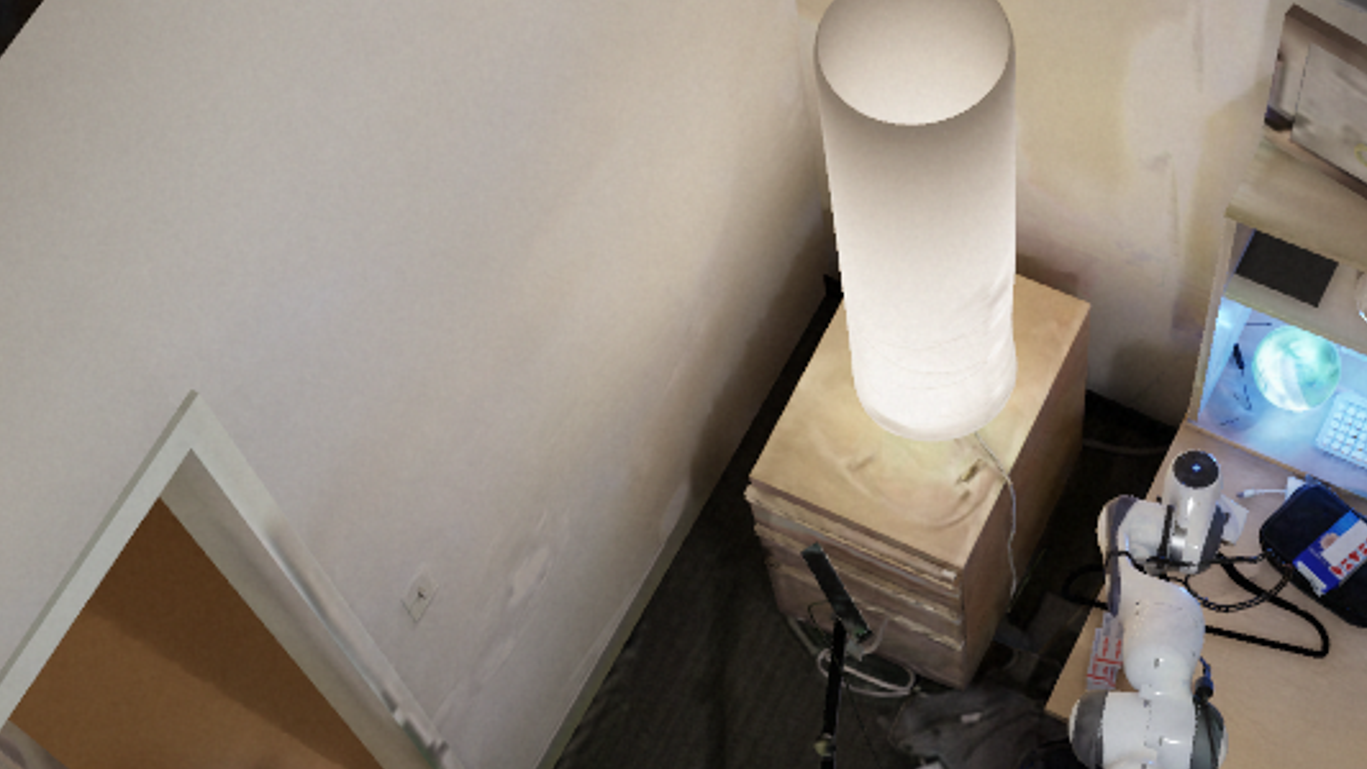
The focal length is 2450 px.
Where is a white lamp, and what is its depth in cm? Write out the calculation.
Location: (922, 42)
Endpoints: (831, 201), (1015, 201)
Size in the image = 1015 - 831 = 184 px
True size ≈ 26.2 cm
Depth = focal length × true size / size in the image = 2450 × 26.2 / 184 = 348.9 cm
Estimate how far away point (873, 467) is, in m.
4.20
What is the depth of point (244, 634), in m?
4.92
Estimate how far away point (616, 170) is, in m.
3.75
